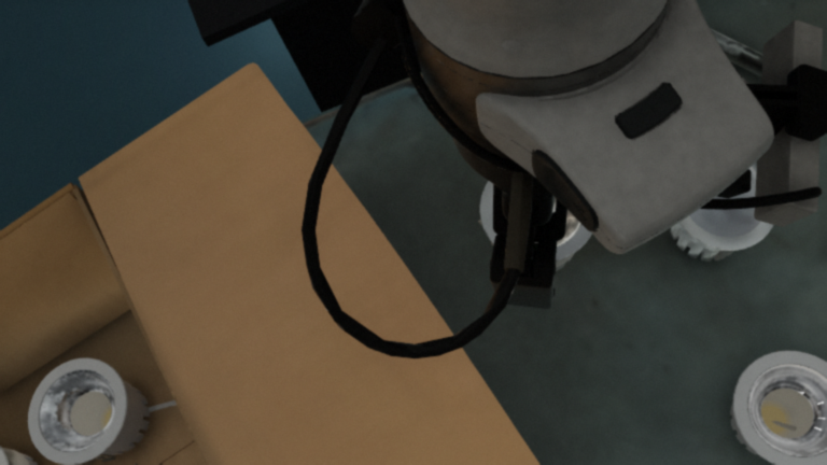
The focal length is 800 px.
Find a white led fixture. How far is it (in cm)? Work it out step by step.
Location: (97, 400)
Edge pixels: (36, 388), (133, 442)
Span in pixels = √((133 − 36)² + (442 − 388)²) = 111 px
Actual span ≈ 7.0 cm
Distance = focal length × actual span ÷ span in pixels = 800 × 7.0 ÷ 111 = 50.5 cm
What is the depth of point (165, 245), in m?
0.438
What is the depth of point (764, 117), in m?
0.250
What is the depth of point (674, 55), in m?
0.251
